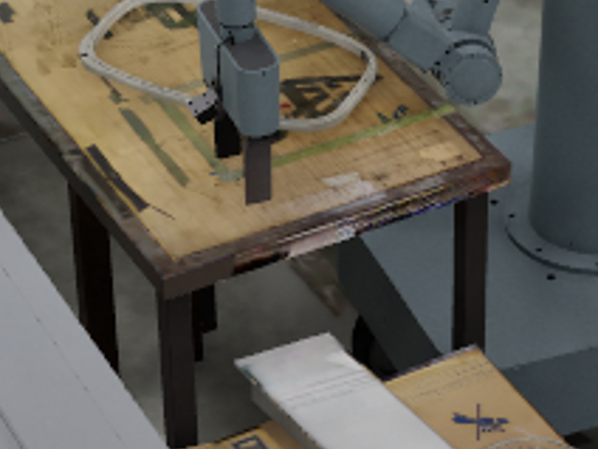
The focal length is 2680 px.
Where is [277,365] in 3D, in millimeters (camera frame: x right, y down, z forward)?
(-24, 163, 3106)

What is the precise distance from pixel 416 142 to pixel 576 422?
633 millimetres

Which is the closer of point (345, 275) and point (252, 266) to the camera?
point (252, 266)

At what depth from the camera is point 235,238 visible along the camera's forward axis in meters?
2.979

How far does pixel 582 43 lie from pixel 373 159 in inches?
19.87

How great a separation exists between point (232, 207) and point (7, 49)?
0.444 meters

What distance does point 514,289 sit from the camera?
11.887 ft

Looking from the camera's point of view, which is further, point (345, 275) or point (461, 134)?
point (345, 275)

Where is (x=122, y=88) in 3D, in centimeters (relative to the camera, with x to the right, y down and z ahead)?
(-21.2, -16.3, 322.7)

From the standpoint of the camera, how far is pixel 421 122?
3.155m

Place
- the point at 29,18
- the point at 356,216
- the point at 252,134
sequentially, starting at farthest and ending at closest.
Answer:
the point at 29,18, the point at 356,216, the point at 252,134

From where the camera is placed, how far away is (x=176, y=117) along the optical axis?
10.418 feet

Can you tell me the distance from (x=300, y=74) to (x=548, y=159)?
513 mm

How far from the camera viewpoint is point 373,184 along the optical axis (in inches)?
120.31

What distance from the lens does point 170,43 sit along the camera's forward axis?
3306 millimetres

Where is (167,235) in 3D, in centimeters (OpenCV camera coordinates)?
(-14.6, 1.3, 298.5)

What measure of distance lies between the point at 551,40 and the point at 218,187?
0.659 m

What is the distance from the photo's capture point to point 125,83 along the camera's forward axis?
3229 mm

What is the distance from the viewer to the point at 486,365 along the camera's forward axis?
3170 millimetres

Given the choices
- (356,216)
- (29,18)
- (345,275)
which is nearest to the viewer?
(356,216)

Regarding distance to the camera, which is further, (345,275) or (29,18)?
(345,275)

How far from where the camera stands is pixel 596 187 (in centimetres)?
360.4

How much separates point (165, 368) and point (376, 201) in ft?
1.006
